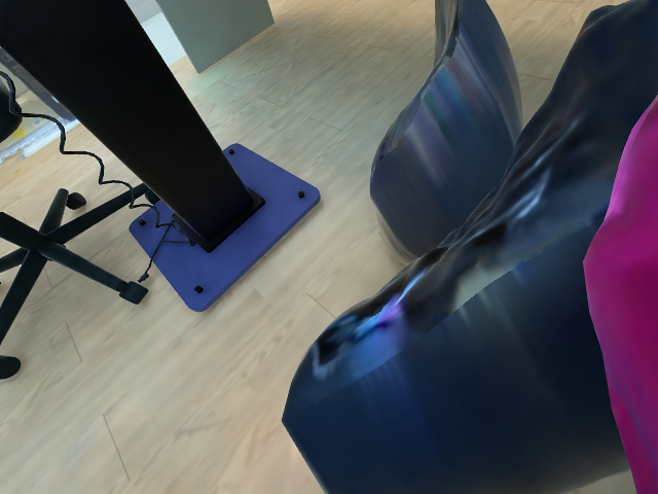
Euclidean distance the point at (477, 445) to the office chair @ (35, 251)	1010 mm
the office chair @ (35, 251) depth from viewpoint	726 mm
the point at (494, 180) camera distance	340 mm
